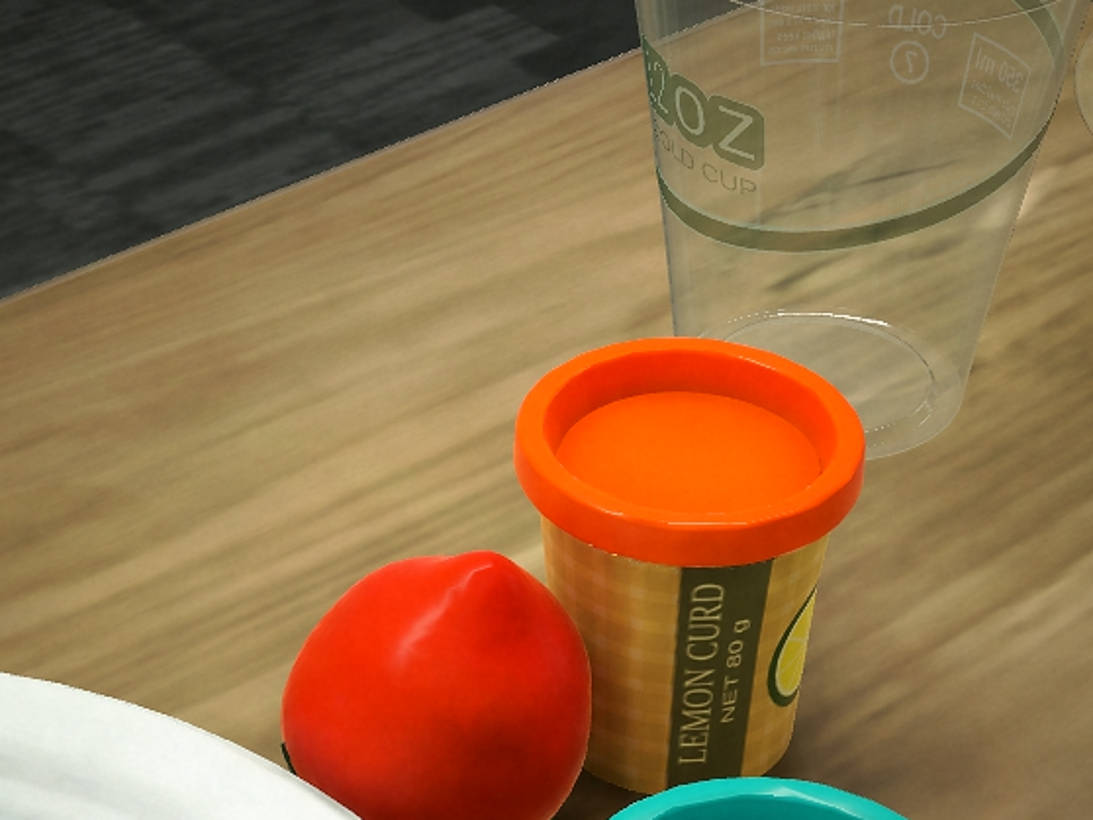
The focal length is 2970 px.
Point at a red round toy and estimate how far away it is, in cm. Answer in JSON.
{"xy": [463, 705], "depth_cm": 41.1}
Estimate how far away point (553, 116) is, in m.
0.632
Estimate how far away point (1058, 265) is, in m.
0.583
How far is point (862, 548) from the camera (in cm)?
50.4
